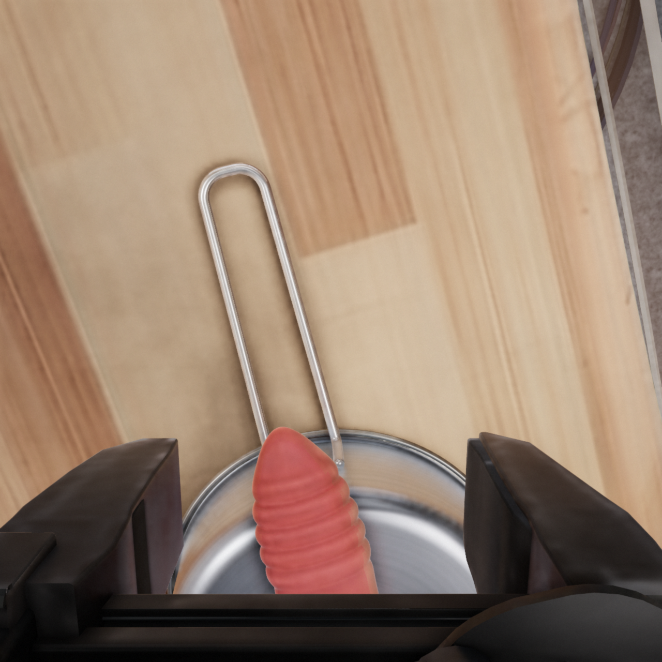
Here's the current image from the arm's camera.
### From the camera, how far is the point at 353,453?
17.3cm.

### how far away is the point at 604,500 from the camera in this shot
9.2cm.

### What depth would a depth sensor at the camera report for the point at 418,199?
16.7cm.

